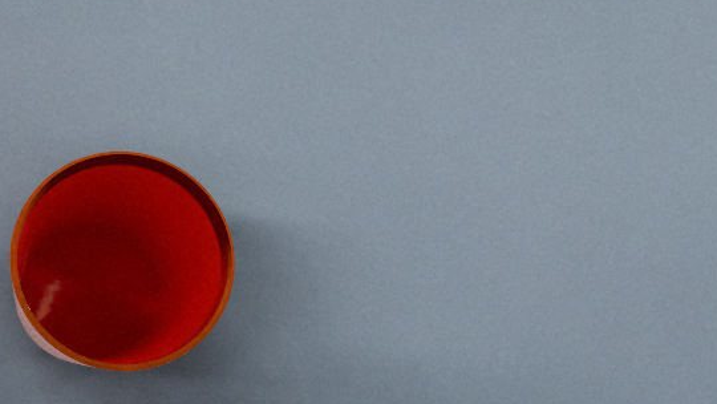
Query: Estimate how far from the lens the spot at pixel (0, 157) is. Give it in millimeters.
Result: 364
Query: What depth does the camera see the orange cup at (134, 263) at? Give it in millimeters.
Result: 372
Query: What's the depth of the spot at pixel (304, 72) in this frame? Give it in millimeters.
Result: 423
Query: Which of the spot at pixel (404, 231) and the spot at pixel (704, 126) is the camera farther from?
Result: spot at pixel (704, 126)
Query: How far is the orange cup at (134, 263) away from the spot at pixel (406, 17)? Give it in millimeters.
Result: 173
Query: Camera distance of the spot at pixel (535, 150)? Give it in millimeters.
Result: 464
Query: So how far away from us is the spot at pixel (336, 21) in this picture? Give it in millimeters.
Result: 435
